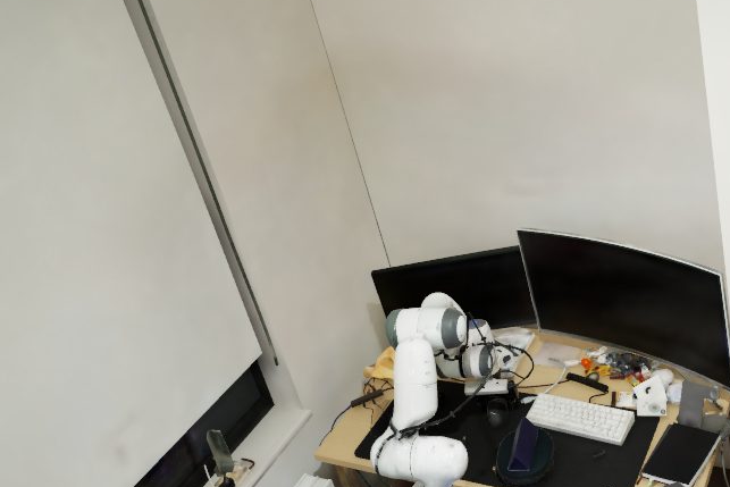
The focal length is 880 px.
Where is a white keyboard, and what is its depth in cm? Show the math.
Location: (617, 419)
Edge pixels: (531, 407), (629, 429)
Size in the image = √((629 - 531)² + (429 - 407)²) = 100 px
Actual size ≈ 32.2 cm
Depth = focal length × actual size / size in the image = 880 × 32.2 / 100 = 283.4 cm
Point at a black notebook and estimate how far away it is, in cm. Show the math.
Location: (682, 446)
Edge pixels: (659, 445), (701, 471)
Size in the image = √((701 - 659)² + (471 - 445)²) = 49 px
Actual size ≈ 14.1 cm
Depth = focal length × actual size / size in the image = 880 × 14.1 / 49 = 253.2 cm
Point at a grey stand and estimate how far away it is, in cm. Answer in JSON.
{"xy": [715, 422], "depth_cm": 257.2}
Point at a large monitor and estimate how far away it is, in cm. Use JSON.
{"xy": [636, 311], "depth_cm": 271.6}
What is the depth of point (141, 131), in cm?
255.3
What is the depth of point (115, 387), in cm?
248.8
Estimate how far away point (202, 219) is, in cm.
276.7
